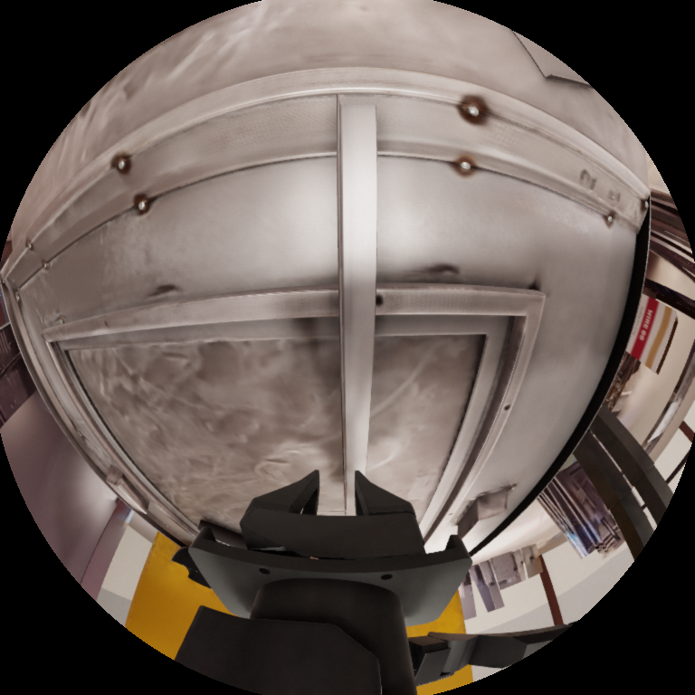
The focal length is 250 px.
the point at (x=300, y=217) depth value (m) = 0.127
camera range to the grey metal panel at (x=189, y=254) (m) = 0.134
further back: the point at (x=539, y=407) or the long silver metal strip at (x=359, y=121) = point at (x=539, y=407)
measured distance the long silver metal strip at (x=359, y=121) to the grey metal panel at (x=189, y=254) (m) = 0.132
closest between the point at (x=324, y=138) and the point at (x=149, y=238) = point at (x=324, y=138)
the point at (x=267, y=405) depth (from camera) (m) = 0.196
the point at (x=539, y=407) / the point at (x=300, y=217) distance (m) = 0.272
